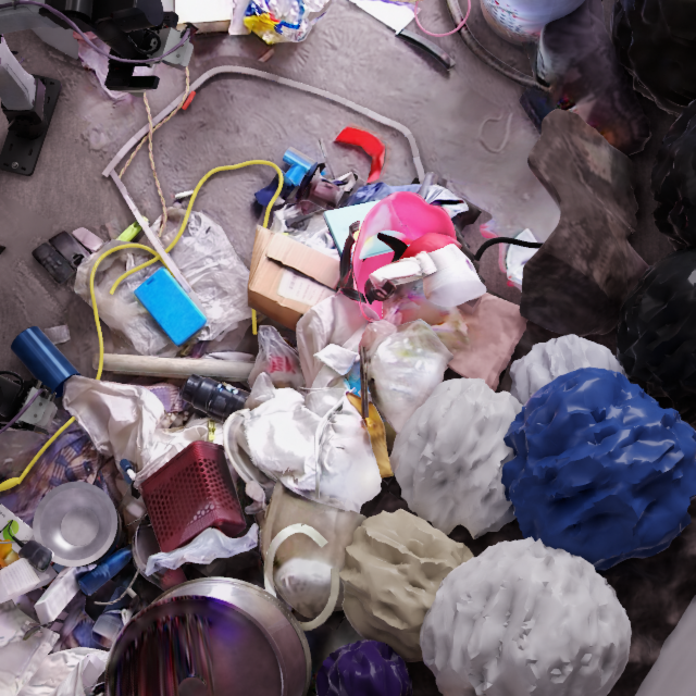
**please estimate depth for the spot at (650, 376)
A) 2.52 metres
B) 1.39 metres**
A

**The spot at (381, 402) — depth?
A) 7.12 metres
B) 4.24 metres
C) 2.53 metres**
C

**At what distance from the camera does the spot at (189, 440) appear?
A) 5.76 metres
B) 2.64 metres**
B

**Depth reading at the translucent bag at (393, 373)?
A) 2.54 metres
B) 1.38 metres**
A

